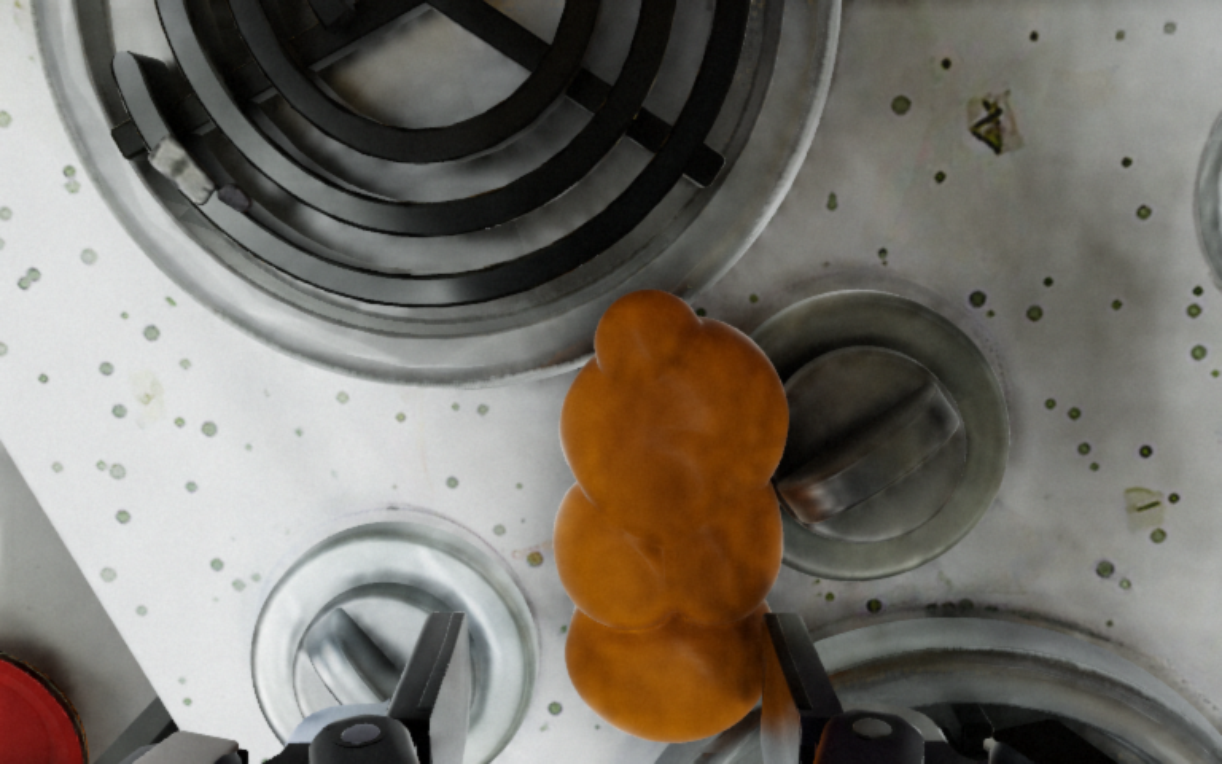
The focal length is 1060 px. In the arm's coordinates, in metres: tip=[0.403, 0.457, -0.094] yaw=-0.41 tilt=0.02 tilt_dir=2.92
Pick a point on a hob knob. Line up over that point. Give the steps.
Hob knob: pixel (869, 419)
Spot straight below the gripper: (613, 657)
Offset right in the image ≈ 0.044 m
Offset up in the image ≈ 0.040 m
Image right, in the arm's axes = (cos(yaw), sin(yaw)) = (cos(-0.41), sin(-0.41)) = (0.917, -0.399)
Image up, in the arm's axes = (-sin(yaw), cos(yaw)) = (0.399, 0.917)
Move = offset right * image right + offset up * image up = 0.044 * (0.917, -0.399) + 0.040 * (0.399, 0.917) = (0.056, 0.019) m
Target = tip + move = (0.403, 0.457) + (0.056, 0.019) = (0.459, 0.476) m
Distance to move = sqrt(0.056^2 + 0.019^2) = 0.059 m
Lined up already (within 0.02 m)? 0.059 >= 0.02, so no
